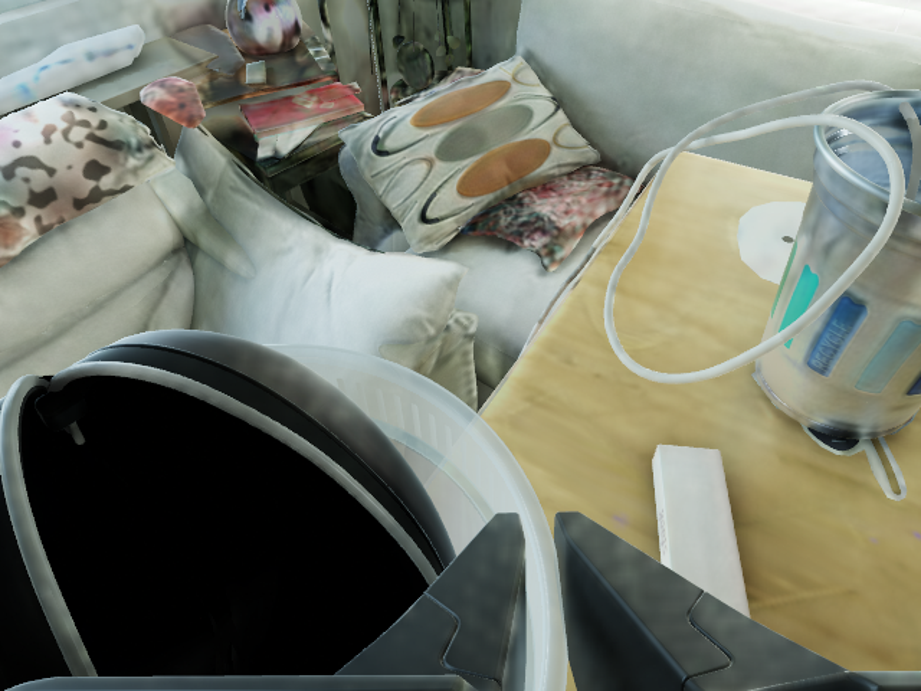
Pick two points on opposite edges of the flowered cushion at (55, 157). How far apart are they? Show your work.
Physical size ≈ 19.4 cm
Edges: (26, 108), (87, 212)
Apparent size = √((87 − 26)² + (212 − 108)²) = 121 px
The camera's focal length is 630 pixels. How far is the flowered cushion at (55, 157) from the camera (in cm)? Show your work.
Depth = focal length × physical size ÷ apparent size = 630 × 19.4 ÷ 121 = 101.0 cm
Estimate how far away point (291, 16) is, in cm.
143.2
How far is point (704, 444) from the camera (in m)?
0.28
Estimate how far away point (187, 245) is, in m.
1.26
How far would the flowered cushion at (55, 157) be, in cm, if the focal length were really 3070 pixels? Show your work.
Depth = focal length × physical size ÷ apparent size = 3070 × 19.4 ÷ 121 = 492.2 cm
